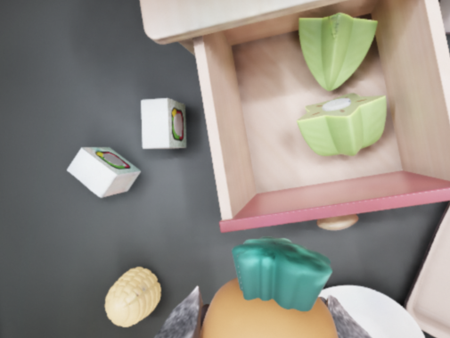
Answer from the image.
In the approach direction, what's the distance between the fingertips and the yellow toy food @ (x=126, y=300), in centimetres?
About 9.8 cm

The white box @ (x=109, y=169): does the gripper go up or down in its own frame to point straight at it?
Down

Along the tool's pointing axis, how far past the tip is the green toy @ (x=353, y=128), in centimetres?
About 9.4 cm

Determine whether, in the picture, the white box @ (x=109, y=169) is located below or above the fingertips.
Above

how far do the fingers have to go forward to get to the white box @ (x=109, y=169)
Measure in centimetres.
About 13.7 cm

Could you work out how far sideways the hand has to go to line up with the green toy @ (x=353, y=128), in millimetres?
Right by 54 mm

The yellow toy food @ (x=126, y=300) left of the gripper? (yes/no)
Yes

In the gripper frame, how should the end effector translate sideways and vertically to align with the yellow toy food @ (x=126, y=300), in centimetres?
Left by 9.2 cm, down by 10.6 cm

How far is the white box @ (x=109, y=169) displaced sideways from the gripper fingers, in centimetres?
Left by 10.8 cm

